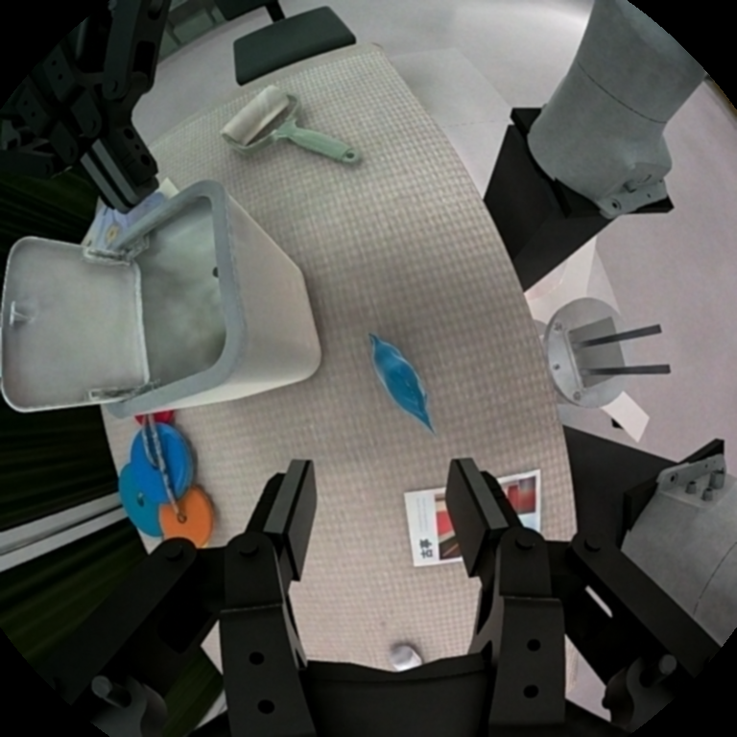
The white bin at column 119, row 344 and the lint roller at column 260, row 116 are 0.355 meters apart.
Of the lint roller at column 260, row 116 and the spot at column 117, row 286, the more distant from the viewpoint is the lint roller at column 260, row 116.
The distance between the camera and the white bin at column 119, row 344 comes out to 0.174 meters.
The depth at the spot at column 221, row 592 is 0.054 meters.
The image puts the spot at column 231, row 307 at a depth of 0.150 meters.
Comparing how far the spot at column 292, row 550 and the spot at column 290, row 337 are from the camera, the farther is the spot at column 290, row 337.
